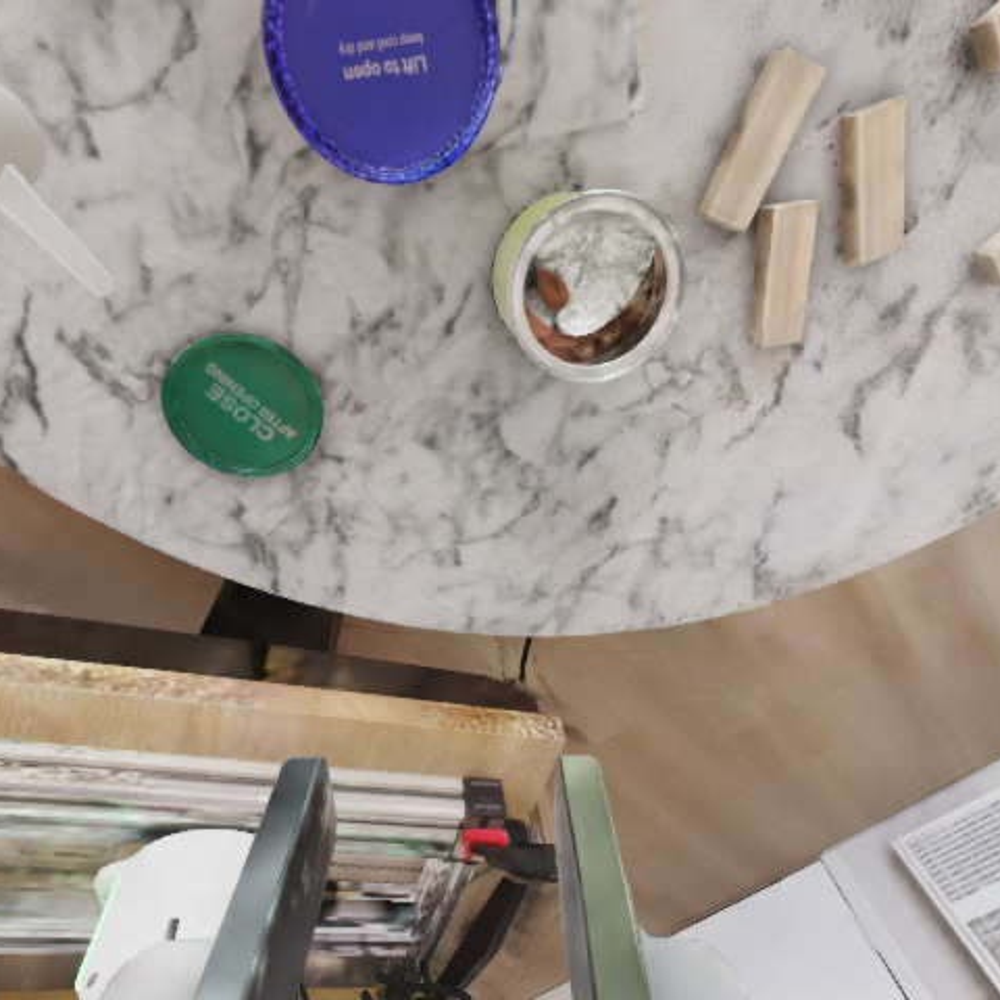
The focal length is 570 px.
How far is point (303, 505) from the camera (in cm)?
36.5
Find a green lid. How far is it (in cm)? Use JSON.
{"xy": [257, 392], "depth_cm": 32.3}
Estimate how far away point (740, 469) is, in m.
0.39
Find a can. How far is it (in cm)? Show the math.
Pixel: (563, 234)
Edges: (491, 286), (685, 286)
Apparent size = 685 - 491 = 194 px
Actual size ~ 9.6 cm
Depth = focal length * actual size / apparent size = 570 * 9.6 / 194 = 28.2 cm
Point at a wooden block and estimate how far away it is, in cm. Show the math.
Pixel: (773, 244)
Edges: (776, 345), (789, 202)
Apparent size = sqrt((789 - 776)**2 + (345 - 202)**2) = 144 px
Actual size ~ 7.6 cm
Depth = focal length * actual size / apparent size = 570 * 7.6 / 144 = 30.1 cm
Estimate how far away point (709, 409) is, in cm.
36.8
